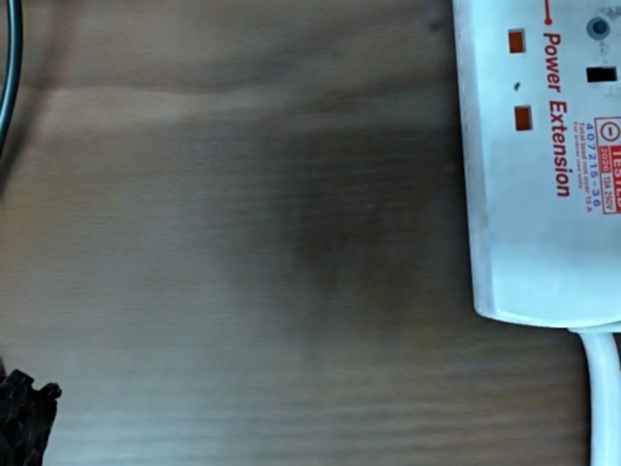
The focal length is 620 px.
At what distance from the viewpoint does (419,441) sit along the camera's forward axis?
189 millimetres

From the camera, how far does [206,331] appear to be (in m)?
0.195

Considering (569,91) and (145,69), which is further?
(145,69)

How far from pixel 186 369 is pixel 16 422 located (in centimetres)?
10.4

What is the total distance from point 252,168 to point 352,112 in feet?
0.122

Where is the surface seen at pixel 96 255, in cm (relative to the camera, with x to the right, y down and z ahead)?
(-6.9, 0.7, 20.0)

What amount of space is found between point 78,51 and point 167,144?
44 mm

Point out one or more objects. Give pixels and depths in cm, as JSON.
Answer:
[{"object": "black charger cable", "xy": [10, 98], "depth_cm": 18.9}]

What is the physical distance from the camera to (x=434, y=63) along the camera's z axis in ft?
0.660

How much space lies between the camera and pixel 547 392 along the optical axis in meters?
0.189

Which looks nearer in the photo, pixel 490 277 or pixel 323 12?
pixel 490 277

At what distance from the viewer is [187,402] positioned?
193 mm

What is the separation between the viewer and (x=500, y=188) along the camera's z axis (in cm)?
17.0

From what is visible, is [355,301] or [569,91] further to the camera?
[355,301]

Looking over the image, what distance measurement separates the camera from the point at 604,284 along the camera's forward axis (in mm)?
165

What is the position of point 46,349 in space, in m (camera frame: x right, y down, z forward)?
(-0.084, 0.037, 0.197)

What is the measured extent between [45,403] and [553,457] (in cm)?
15.0

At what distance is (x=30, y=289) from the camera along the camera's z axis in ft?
0.654
